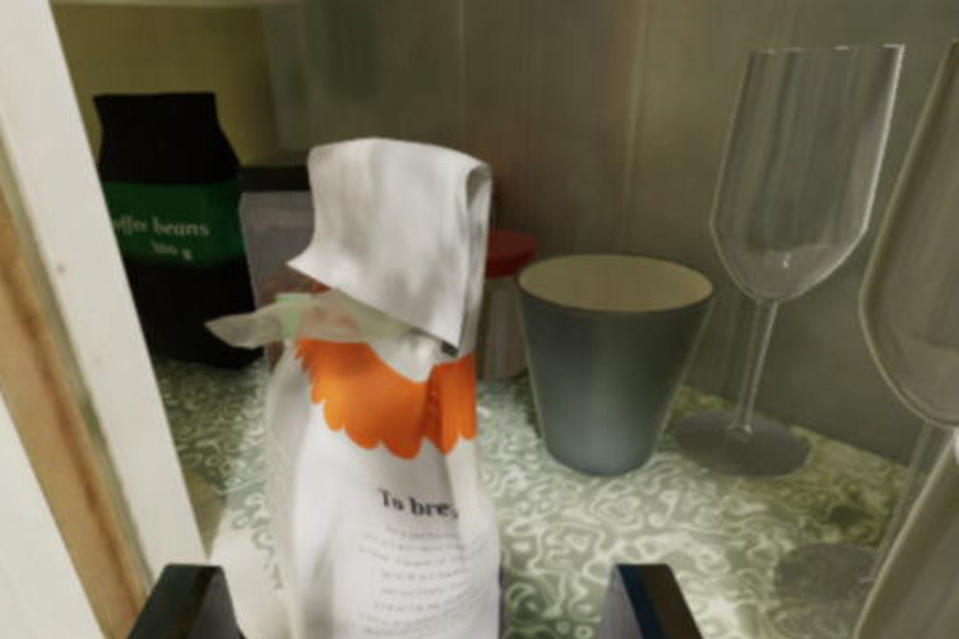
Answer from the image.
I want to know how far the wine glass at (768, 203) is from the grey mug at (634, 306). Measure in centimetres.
9.7 centimetres
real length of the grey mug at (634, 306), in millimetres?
126 millimetres
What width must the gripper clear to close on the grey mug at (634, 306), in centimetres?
7.7 centimetres
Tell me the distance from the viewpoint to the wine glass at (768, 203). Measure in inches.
10.4 inches
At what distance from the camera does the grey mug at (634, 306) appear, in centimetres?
34.8 centimetres
